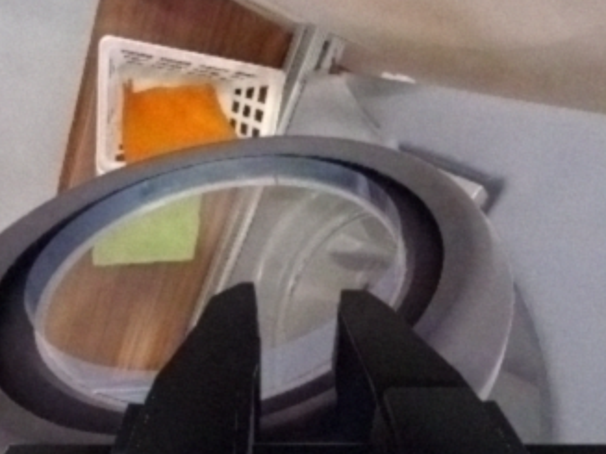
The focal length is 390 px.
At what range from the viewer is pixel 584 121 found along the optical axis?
0.184 m

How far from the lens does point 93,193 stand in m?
0.230

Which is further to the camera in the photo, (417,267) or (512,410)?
(512,410)

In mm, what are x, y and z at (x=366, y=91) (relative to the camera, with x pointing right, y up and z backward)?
(44, 103, -298)

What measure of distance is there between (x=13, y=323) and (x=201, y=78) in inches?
10.67

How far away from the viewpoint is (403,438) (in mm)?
56

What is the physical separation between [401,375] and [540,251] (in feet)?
0.492

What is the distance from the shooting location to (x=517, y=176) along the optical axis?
0.202m

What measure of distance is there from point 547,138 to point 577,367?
0.101 m

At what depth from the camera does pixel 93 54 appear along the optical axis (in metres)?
0.302

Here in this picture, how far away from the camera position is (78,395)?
12.2 centimetres

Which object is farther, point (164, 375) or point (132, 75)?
point (132, 75)

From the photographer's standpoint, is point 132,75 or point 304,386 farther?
point 132,75

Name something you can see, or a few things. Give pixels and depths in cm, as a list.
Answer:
- white basket (112, 52): 26.7 cm

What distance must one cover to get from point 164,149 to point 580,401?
293 mm

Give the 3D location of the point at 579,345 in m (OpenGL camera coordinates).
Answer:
(0.109, -0.048, -0.173)

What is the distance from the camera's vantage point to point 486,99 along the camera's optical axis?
222 millimetres

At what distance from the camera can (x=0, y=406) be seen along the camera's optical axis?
0.103 meters
